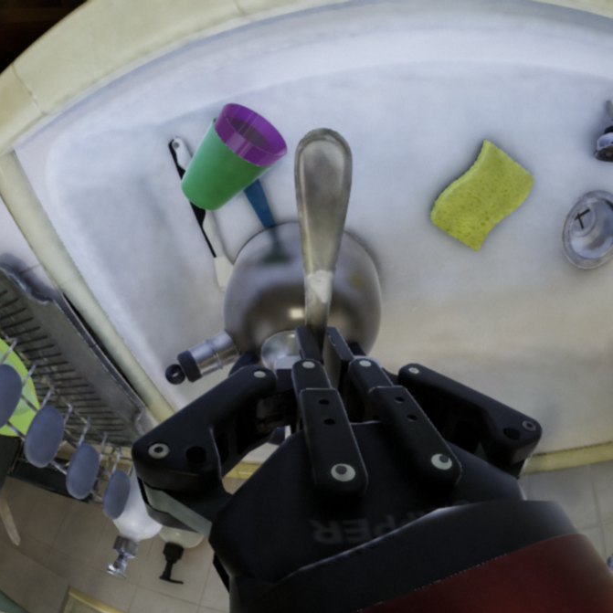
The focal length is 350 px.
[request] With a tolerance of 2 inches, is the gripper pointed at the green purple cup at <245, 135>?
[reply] no
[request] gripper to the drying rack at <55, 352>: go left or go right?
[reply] Looks like left.
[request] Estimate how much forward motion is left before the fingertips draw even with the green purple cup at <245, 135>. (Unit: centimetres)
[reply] I'd say 24.1 centimetres.
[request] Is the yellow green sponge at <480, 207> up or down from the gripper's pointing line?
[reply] It's up in the gripper's frame.
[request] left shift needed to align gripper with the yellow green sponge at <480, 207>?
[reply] no
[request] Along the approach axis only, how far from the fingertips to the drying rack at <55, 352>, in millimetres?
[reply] Looks like 158 millimetres.
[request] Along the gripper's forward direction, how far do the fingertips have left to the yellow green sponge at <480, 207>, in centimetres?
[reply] About 17.8 centimetres, forward only.
